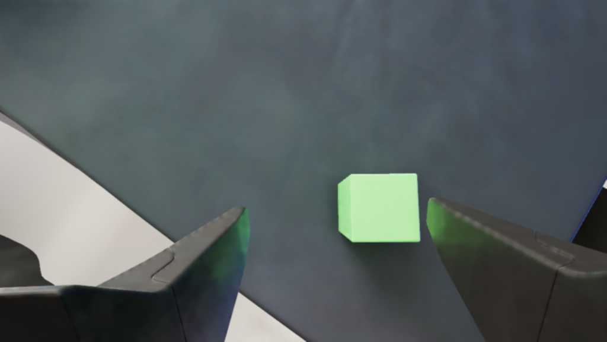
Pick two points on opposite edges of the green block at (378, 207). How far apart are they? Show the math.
True size ≈ 2.8 cm
Endpoints: (378, 174), (379, 242)
Size in pixels = √((379 − 378)² + (242 − 174)²) = 68 px
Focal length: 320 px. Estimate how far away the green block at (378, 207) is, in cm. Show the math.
Distance = focal length × true size ÷ size in pixels = 320 × 2.8 ÷ 68 = 13.2 cm
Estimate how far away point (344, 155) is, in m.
0.20
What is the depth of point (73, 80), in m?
0.21
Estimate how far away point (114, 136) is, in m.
0.20
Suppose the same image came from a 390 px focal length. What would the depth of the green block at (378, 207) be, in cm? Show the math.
Distance = focal length × true size ÷ size in pixels = 390 × 2.8 ÷ 68 = 16.1 cm
